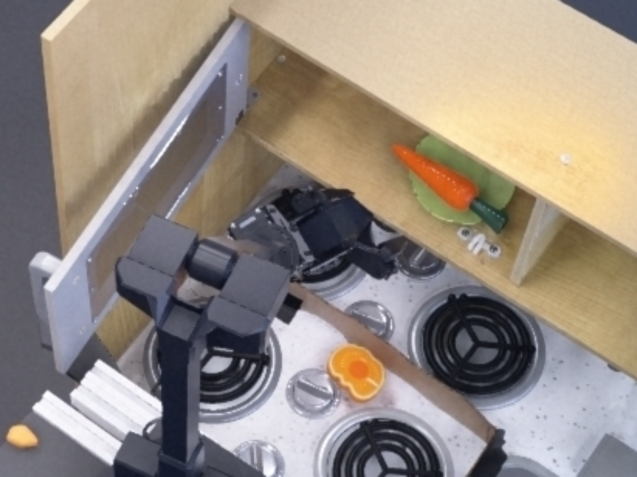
- Does a 0.1 m opening suffice to grasp the orange toy fruit slice @ (x=355, y=377) across its width? Return a boolean.
- True
- Say how far the grey microwave door @ (x=124, y=214) is from the orange toy carrot @ (x=425, y=168).
- Estimated: 0.30 m.
- Which is the more distant of the grey microwave door @ (x=124, y=214) and the orange toy fruit slice @ (x=355, y=377)?
- The orange toy fruit slice is further.
